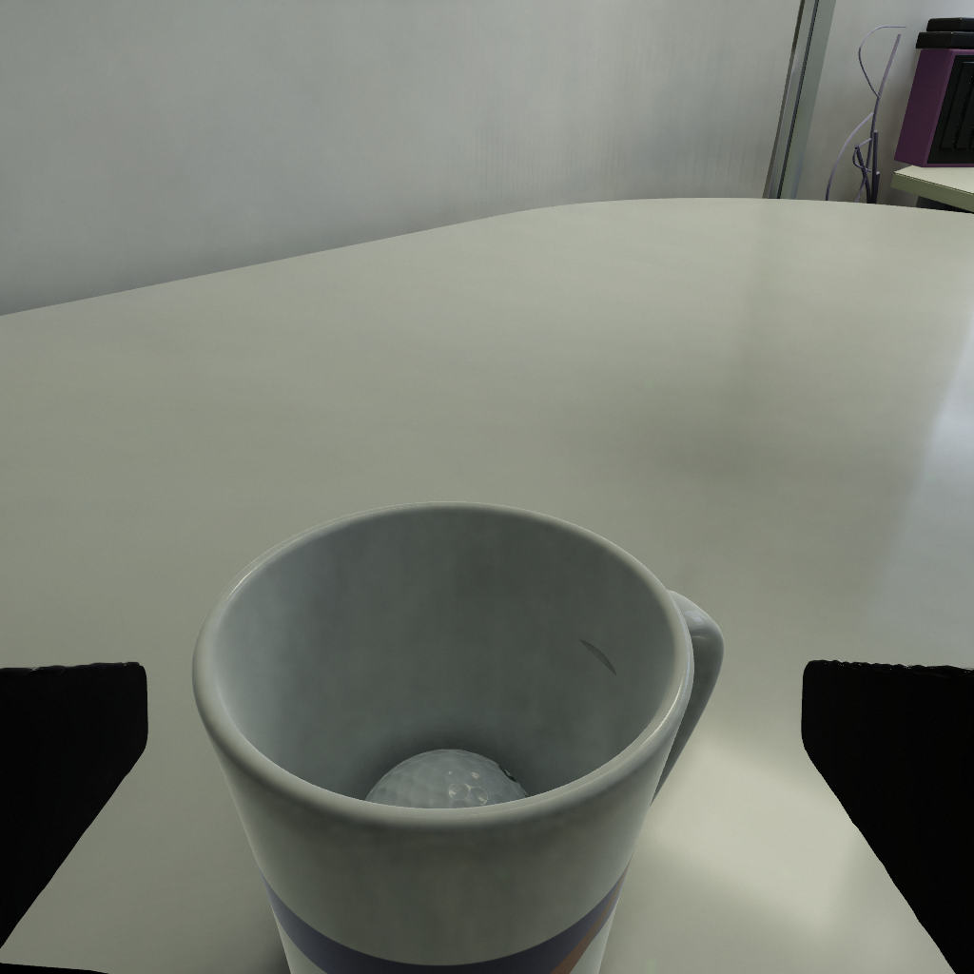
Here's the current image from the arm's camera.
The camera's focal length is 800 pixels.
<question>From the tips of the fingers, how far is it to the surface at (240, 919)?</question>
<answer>0.13 m</answer>
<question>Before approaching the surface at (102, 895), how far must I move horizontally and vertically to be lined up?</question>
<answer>left: 0.09 m, down: 0.08 m</answer>
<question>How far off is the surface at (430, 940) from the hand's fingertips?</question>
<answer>0.04 m</answer>
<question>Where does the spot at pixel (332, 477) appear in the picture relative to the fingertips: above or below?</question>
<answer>above</answer>
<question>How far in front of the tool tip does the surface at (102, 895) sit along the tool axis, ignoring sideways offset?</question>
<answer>0.08 m</answer>
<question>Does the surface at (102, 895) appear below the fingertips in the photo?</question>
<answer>yes</answer>
